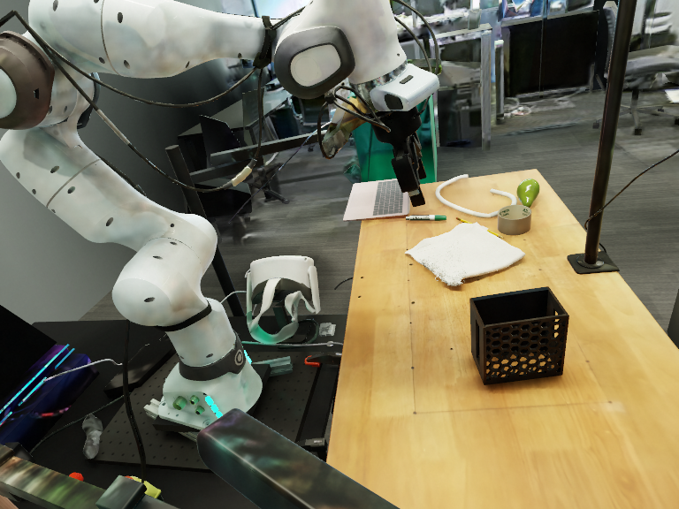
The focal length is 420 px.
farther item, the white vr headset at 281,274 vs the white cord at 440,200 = the white cord
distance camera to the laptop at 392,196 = 1456 millimeters
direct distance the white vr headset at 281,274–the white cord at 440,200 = 619 millimeters
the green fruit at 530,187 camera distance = 1232 millimeters
